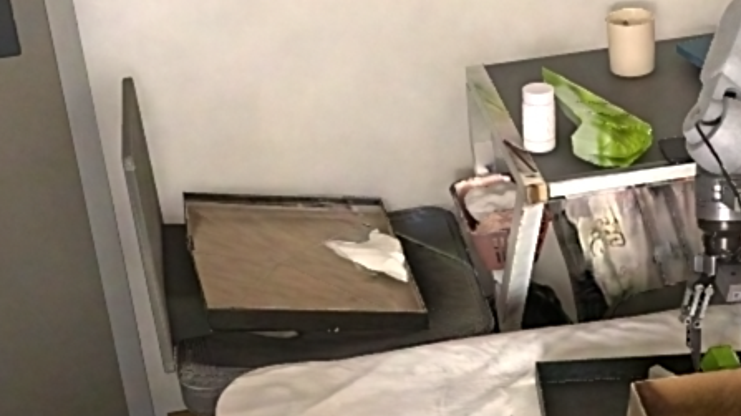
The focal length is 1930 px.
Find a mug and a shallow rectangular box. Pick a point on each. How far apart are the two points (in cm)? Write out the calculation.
Mug: at (627, 25), depth: about 308.1 cm
Shallow rectangular box: at (262, 289), depth: about 288.9 cm
Gap across the image: about 69.0 cm
Depth gap = 308.1 - 288.9 = 19.2 cm
Distance = sqrt(gap across the image^2 + depth gap^2) = sqrt(69.0^2 + 19.2^2) = 71.6 cm
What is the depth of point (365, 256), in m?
3.00
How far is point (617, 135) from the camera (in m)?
2.78
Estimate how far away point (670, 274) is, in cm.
315.6
